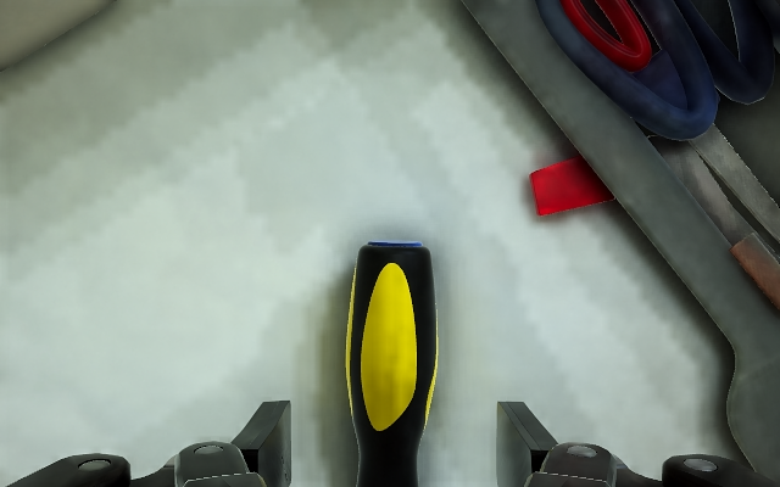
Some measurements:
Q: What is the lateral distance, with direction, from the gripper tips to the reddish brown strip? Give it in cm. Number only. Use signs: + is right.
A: 11.3
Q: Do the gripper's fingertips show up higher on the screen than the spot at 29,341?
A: no
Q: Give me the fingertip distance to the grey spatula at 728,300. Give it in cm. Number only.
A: 11.9
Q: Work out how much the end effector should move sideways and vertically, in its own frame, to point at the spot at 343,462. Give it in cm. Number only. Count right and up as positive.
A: (-1.7, -2.6)
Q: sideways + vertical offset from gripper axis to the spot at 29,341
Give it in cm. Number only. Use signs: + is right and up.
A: (-12.4, 1.5)
